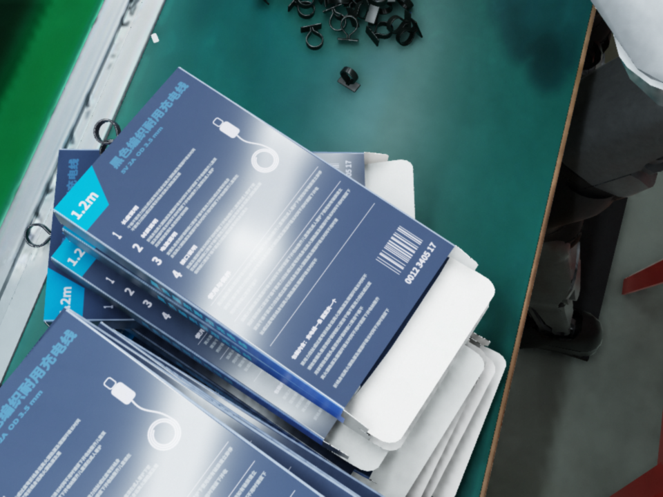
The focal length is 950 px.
What's the length of the vector from the spot at column 218, row 279 to the spot at column 467, row 310? [cm] Number only.
11.8
If you measured from the camera, would the spot at column 162, row 471 or the spot at column 282, row 285 be closer?
spot at column 162, row 471
Looking at this photo, what's the depth of the spot at column 219, row 241? [cm] Number only.
43.8
Is the spot at column 516, row 179 nearer the camera than the spot at column 467, row 310, or is it the reverse?
spot at column 467, row 310
how far is it the spot at column 282, row 285 to the spot at column 162, row 471
[cm] Number only.
10.3
Quick one: depth of the spot at column 420, row 495? [cm] Number only.
49.2
Tell me the distance from the viewpoint to the spot at column 218, row 279. [cm] Number only.
43.1
